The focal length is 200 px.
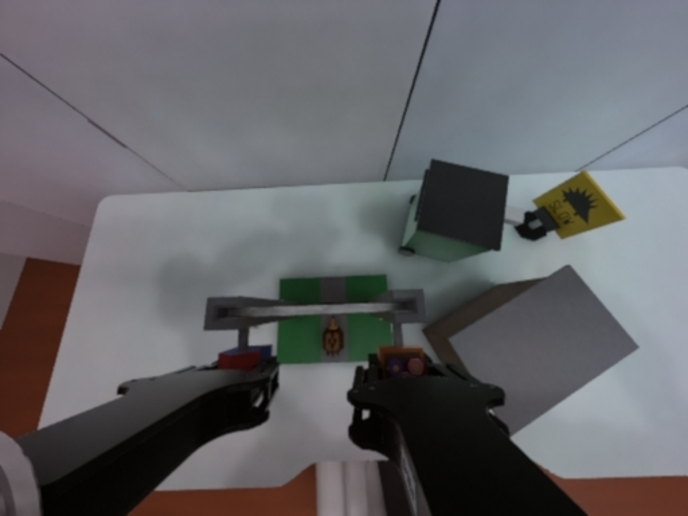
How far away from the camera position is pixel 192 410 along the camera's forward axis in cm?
9.4

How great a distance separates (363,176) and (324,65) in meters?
0.201

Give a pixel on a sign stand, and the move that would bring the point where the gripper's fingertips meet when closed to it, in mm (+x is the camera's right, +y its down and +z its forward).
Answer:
(531,231), offset (297, -144, 189)

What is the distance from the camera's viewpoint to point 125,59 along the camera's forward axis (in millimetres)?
201

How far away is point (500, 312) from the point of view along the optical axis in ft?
0.764

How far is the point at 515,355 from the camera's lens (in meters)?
0.222

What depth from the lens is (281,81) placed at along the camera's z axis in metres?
0.223

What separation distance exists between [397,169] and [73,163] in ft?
1.792

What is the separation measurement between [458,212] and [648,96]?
277mm

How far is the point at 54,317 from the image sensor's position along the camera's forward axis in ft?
3.618

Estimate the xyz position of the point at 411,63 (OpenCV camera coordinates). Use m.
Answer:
(0.070, -0.200, 0.210)

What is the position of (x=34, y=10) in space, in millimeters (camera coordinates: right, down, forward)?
(-253, -203, 167)

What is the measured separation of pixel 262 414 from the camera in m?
0.117

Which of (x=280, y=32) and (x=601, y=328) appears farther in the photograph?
(x=601, y=328)

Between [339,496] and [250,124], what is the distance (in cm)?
102.3

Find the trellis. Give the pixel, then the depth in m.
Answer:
(329, 309), 0.168 m

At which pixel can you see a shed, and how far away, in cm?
(536, 331), 22.7 cm

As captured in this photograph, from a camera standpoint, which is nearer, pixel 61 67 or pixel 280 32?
pixel 280 32

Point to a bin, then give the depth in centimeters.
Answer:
(453, 194), 27.2 centimeters

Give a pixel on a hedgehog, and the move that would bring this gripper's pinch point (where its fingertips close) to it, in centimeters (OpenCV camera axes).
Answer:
(328, 343), offset (-7.2, 3.2, 12.0)

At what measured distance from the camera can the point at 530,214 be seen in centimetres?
38.3

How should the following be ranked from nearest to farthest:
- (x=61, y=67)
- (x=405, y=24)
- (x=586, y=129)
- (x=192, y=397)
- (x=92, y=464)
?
(x=92, y=464) → (x=192, y=397) → (x=405, y=24) → (x=61, y=67) → (x=586, y=129)
